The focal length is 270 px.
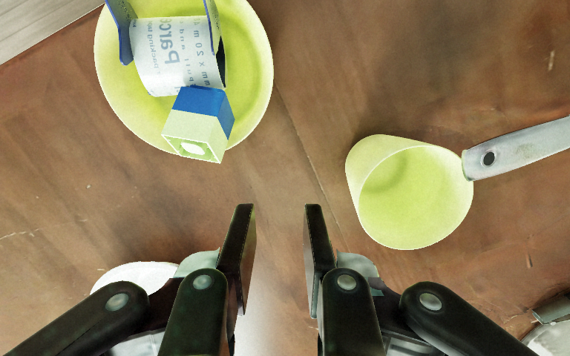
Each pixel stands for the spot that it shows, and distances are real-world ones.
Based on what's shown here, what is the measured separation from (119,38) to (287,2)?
12.5 cm

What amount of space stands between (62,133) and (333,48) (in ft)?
0.825

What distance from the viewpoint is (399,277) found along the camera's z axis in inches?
11.98

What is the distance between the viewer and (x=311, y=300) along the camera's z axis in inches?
3.28

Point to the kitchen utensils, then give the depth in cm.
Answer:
(552, 314), 30.2 cm

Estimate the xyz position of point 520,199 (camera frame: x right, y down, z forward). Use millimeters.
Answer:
(235, 21, 272)

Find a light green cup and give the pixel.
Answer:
[394,190]

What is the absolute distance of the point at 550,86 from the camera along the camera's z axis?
0.236 meters

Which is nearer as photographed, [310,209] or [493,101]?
[310,209]

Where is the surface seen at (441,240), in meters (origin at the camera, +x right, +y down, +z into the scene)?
(0.165, 0.066, 0.288)

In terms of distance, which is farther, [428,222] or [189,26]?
[428,222]

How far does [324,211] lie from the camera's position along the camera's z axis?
0.276m

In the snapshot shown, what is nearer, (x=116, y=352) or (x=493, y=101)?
(x=116, y=352)

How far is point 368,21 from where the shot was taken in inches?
8.59

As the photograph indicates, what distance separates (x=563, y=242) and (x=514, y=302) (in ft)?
0.285

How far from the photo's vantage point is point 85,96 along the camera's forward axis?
0.237 meters

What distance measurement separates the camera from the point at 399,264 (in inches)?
11.74

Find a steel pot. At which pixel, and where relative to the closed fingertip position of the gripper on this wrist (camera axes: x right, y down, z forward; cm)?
(492, 161), offset (12.2, -2.8, 4.4)

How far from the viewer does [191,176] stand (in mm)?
263

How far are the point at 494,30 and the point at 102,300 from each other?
0.992 feet

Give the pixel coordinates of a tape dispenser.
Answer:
(186, 50)
